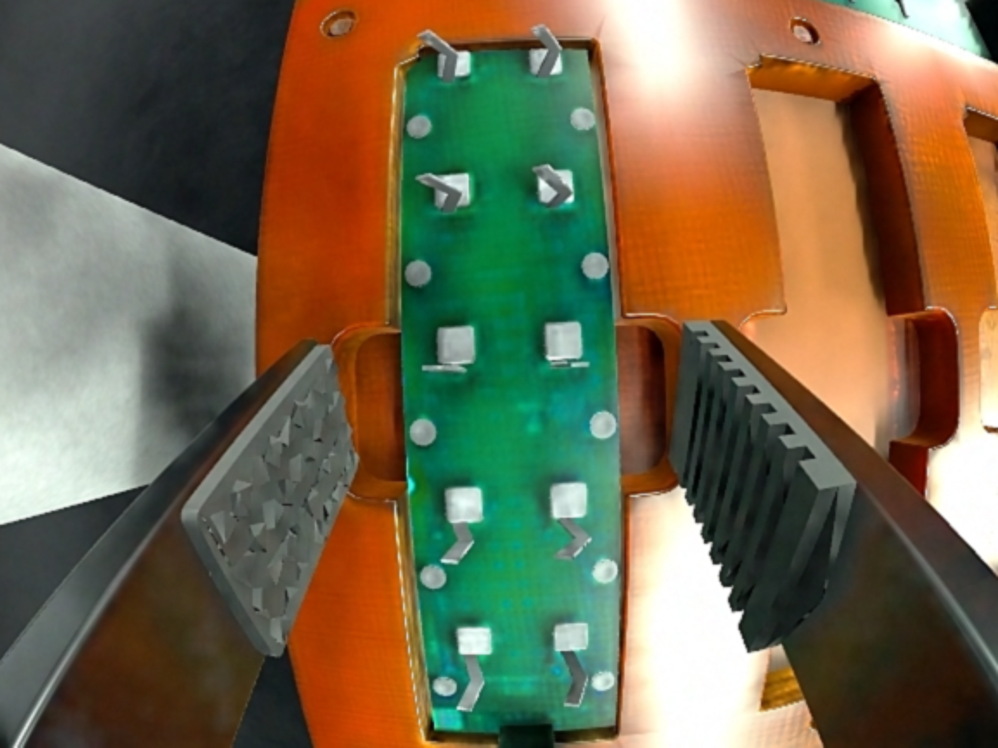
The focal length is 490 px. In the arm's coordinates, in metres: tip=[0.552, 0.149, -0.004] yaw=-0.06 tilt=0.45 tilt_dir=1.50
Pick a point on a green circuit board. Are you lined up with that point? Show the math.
Green circuit board: pixel (516, 276)
Where the gripper would land: (516, 394)
Error right in the picture ≈ 0.001 m
Error up in the picture ≈ 0.024 m
Picture right, in the arm's axes = (cos(yaw), sin(yaw)) = (cos(-0.06), sin(-0.06)) = (0.998, -0.060)
Picture up, in the arm's axes = (-sin(yaw), cos(yaw)) = (0.060, 0.998)
Move = error right × picture right + error up × picture up = 0.001 × (0.998, -0.060) + 0.024 × (0.060, 0.998) = (0.002, 0.024) m
New position = tip + move = (0.552, 0.149) + (0.002, 0.024) = (0.554, 0.173) m
Distance to move = √(0.002² + 0.024²) = 0.024 m
Lined up (within 0.02 m)? 0.024 ≥ 0.02, so no
